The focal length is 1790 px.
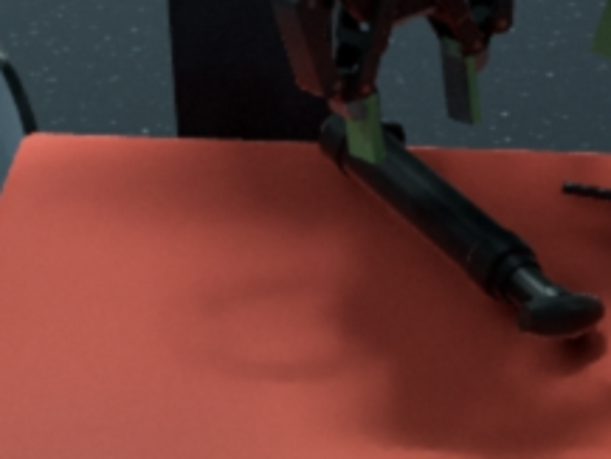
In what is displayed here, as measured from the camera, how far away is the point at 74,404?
887 mm

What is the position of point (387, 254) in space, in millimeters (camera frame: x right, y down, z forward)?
(45, 14, 986)

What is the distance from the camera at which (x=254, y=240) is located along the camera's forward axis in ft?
3.275

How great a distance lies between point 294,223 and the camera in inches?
39.80

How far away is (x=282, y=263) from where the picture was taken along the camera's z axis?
38.61 inches

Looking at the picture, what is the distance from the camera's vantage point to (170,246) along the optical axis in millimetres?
995

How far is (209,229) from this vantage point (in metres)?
1.008

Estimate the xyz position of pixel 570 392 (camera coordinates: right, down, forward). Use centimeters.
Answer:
(13.1, 8.1, 88.9)

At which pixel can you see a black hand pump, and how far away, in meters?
[420, 206], 0.974 meters

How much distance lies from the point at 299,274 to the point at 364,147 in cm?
7.7

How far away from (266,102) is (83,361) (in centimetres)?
65.1

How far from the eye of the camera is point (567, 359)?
911mm

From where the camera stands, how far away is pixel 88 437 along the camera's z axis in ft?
2.843
